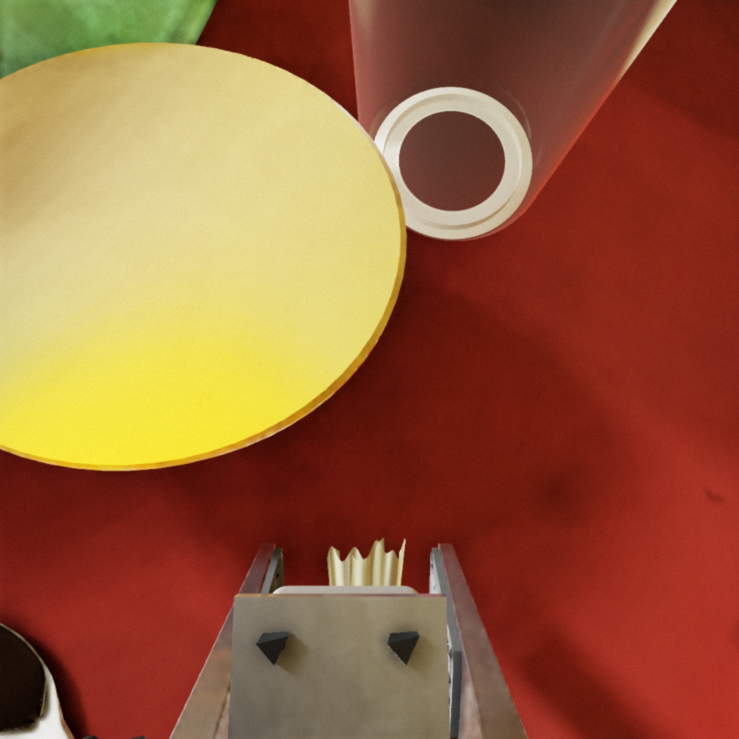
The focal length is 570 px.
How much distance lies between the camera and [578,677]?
0.194 meters

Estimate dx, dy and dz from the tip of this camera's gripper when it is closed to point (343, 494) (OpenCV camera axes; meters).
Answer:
(-0.006, -0.019, 0.032)

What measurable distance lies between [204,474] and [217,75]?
128 mm

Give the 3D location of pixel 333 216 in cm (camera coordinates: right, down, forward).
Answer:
(-0.9, -4.0, 14.7)

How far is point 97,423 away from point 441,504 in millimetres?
116

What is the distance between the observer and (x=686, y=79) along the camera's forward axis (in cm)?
22.2

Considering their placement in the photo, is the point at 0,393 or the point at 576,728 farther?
the point at 576,728

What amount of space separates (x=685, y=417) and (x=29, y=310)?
211 millimetres

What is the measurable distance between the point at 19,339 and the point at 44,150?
0.167 feet

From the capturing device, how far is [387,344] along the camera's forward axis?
8.24 inches

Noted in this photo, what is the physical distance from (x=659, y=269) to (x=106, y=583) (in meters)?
0.229

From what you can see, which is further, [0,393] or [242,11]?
[242,11]

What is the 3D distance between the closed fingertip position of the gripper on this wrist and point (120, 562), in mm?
89

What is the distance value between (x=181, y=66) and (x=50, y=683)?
0.649 feet

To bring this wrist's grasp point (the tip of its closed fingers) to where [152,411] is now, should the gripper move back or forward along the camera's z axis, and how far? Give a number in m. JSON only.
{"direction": "back", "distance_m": 0.029}

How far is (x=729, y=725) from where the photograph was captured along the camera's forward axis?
192 millimetres

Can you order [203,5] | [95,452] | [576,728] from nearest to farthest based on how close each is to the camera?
[95,452] < [576,728] < [203,5]

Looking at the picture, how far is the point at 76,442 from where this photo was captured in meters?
0.140

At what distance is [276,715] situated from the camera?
70mm

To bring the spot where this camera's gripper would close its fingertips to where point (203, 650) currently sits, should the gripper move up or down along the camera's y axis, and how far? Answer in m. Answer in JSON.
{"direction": "down", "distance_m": 0.033}

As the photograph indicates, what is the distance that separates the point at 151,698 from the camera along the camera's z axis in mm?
194

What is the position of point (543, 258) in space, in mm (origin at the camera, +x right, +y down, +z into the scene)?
(65, -42, 213)

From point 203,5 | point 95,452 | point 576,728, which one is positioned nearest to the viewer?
point 95,452

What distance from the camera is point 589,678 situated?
19.4 cm

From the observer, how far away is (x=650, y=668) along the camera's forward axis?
0.194 m

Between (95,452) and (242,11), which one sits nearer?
(95,452)

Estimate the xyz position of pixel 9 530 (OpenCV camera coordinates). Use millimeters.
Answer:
(-128, 57, 202)
